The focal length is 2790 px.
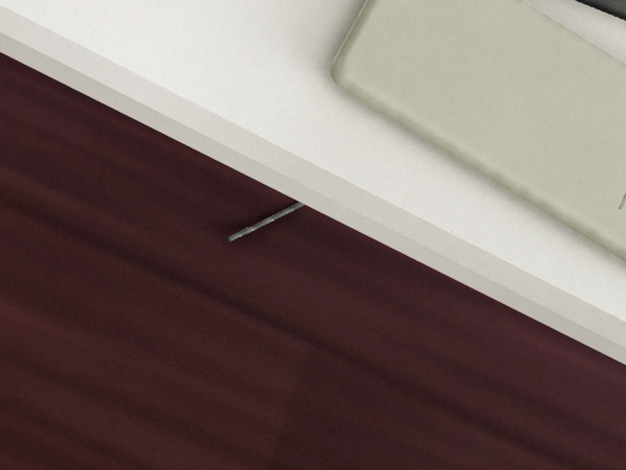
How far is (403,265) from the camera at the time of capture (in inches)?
74.99

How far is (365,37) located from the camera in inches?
41.56

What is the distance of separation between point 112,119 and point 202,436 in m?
0.228

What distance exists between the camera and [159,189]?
186.3 centimetres

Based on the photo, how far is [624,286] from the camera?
1.064 metres

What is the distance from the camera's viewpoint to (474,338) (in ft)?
6.236

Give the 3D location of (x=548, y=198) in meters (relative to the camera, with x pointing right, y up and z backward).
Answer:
(0.089, 0.014, -1.055)

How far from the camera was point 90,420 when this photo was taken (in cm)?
177.9

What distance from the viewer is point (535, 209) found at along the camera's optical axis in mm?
1064

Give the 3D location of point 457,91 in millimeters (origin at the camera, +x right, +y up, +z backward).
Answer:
(55, 54, -1060)

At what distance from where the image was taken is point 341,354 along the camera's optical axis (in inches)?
73.26

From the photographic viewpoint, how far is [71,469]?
1.761 meters

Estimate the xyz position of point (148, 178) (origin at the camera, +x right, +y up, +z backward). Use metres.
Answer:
(-0.110, 0.038, -1.864)
